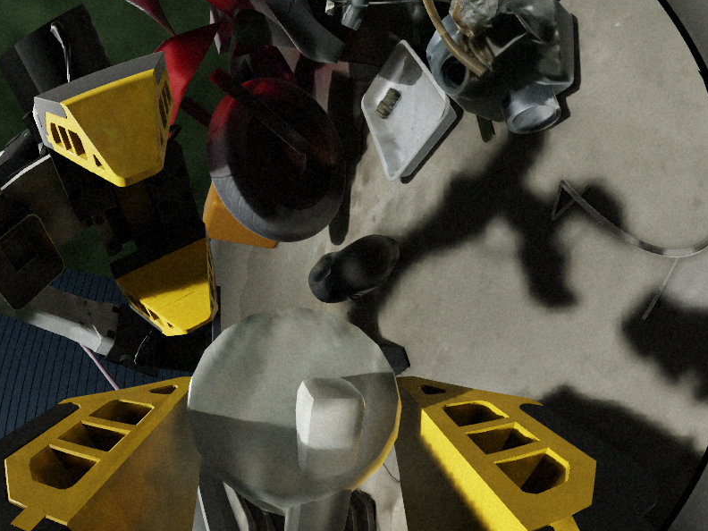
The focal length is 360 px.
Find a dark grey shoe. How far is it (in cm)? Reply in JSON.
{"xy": [351, 265], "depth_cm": 75.8}
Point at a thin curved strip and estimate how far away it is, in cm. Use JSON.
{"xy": [591, 211], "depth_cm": 34.1}
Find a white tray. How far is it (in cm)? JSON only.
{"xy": [421, 100], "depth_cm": 72.6}
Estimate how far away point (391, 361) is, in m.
0.611
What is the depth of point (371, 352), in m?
0.079
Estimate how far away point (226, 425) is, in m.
0.065
